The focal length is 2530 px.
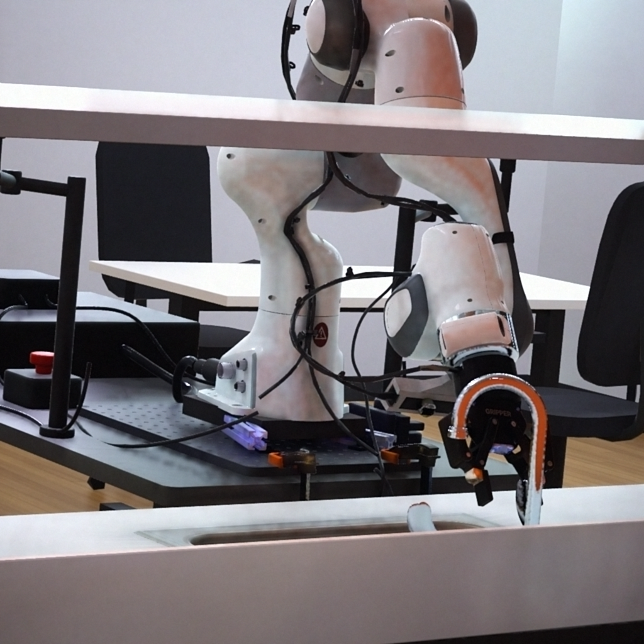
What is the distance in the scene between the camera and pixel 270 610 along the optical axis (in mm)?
2371

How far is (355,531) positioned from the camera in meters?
3.013

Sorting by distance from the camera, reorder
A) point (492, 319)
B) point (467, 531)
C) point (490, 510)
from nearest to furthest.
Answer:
1. point (467, 531)
2. point (492, 319)
3. point (490, 510)

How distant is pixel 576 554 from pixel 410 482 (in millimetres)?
772

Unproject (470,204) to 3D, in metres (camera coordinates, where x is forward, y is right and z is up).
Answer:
(3.038, 0.178, 0.141)

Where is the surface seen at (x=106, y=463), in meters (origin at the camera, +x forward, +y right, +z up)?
(3.251, -0.276, -0.182)

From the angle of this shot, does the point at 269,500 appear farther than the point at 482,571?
Yes

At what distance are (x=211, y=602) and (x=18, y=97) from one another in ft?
1.627

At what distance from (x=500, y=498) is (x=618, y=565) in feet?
2.168

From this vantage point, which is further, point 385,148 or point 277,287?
point 277,287

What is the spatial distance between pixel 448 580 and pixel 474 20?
2.968ft

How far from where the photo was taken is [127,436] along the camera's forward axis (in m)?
3.471

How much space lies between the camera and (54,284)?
4.041 metres

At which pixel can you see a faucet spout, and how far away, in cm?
(465, 395), 265.4 cm

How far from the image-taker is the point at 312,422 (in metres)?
3.408

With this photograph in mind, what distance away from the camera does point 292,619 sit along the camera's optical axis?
94.01 inches

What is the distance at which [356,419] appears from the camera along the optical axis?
3.448 metres

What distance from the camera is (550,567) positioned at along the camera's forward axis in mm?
2570
